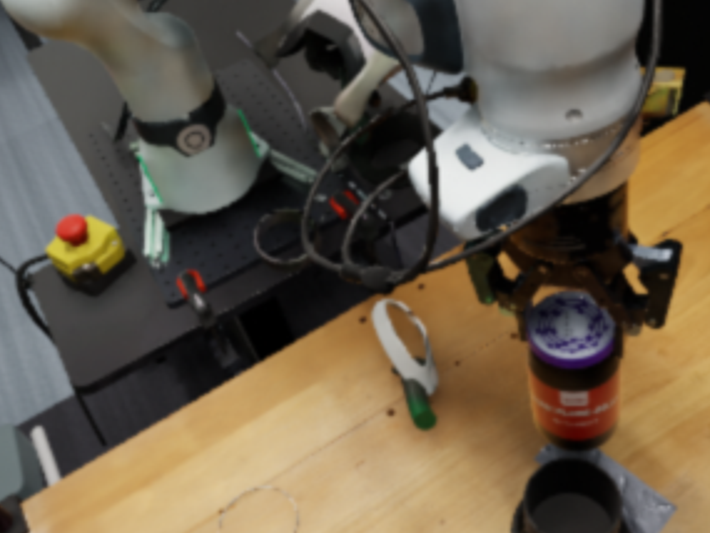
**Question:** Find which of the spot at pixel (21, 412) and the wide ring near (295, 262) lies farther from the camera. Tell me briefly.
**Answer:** The spot at pixel (21, 412) is the more distant one.

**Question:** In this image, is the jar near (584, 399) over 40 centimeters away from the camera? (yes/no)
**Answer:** yes

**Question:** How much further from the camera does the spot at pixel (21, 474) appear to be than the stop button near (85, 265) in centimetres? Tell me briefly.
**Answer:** by 74.7 centimeters

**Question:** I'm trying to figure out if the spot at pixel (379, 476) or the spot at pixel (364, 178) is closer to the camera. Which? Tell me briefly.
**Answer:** The spot at pixel (379, 476), I think.

